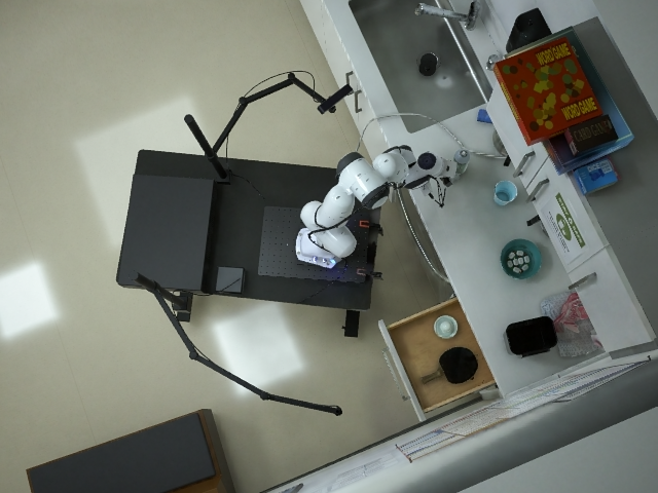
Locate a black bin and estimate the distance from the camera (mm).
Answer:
(537, 343), 3244 mm

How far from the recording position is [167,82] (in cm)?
450.7

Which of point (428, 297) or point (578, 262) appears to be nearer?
point (578, 262)

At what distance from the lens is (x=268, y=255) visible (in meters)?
3.394

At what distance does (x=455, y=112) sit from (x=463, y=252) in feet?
2.290

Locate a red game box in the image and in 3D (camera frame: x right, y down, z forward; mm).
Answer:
[543,95], at (639, -452, 2359)

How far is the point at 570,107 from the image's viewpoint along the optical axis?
234.7 centimetres

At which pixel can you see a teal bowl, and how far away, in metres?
(508, 248), 3.316 metres

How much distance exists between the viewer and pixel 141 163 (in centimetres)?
351.0

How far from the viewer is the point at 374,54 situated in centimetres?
370.2

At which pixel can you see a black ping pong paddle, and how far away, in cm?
(453,358), 340.1 cm

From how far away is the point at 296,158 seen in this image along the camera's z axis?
172.17 inches

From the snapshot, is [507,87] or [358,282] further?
[358,282]

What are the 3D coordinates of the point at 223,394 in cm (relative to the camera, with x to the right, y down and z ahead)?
(-54.9, 77.4, 412.4)

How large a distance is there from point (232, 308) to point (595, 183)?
232.7 centimetres

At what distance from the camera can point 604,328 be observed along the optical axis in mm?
2681

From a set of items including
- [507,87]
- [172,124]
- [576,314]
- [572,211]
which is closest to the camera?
[507,87]

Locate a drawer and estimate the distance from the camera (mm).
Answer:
[414, 354], 3425 mm

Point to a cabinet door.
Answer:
(610, 308)

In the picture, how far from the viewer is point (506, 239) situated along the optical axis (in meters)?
3.342

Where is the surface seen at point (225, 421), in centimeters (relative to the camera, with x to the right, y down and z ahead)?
(-53.4, 90.7, 409.5)

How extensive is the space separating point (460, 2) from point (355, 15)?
497mm

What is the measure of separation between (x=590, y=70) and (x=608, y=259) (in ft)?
1.904
